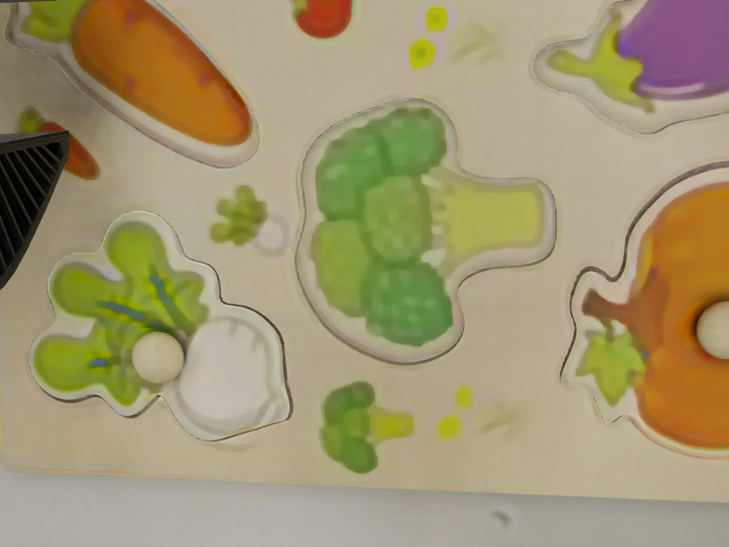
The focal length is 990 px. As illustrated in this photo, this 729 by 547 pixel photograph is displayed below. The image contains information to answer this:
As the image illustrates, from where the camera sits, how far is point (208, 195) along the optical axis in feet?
0.801

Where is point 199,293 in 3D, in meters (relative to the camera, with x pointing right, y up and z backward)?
(-0.042, -0.005, -0.250)

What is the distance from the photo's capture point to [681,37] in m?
0.226

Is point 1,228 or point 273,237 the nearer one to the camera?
point 1,228

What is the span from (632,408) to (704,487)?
27 millimetres

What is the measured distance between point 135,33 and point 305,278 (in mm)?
74

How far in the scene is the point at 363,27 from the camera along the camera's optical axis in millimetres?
231

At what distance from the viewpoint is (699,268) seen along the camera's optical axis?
9.20 inches

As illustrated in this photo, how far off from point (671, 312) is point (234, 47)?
12.2 centimetres

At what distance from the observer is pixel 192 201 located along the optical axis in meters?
0.245

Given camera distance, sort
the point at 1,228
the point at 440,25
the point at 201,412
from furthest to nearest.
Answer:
the point at 201,412
the point at 440,25
the point at 1,228

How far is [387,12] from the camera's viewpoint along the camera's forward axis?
0.755ft

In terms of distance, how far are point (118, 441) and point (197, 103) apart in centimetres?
9.2

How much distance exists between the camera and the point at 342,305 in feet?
0.816

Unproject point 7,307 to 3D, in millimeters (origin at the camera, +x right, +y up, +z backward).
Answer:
(-94, -9, -257)

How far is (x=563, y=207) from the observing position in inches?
9.24

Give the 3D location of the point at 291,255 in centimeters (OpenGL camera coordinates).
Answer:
(-1.8, 0.5, -24.5)

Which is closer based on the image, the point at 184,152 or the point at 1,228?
the point at 1,228

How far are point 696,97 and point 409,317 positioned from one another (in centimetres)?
8.5

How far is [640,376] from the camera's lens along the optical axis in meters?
0.241

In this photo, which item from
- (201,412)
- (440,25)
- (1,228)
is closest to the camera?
(1,228)

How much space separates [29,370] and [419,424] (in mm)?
104
